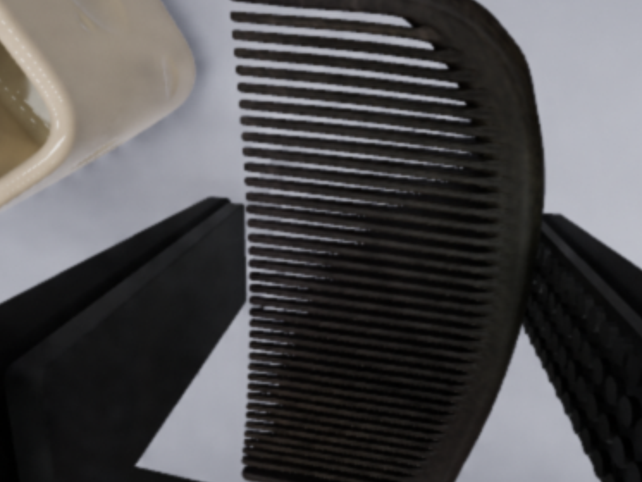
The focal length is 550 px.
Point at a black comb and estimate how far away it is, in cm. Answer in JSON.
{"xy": [386, 434], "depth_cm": 11.4}
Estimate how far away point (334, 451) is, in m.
0.119
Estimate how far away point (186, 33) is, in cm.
22.9
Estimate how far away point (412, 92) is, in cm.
8.4
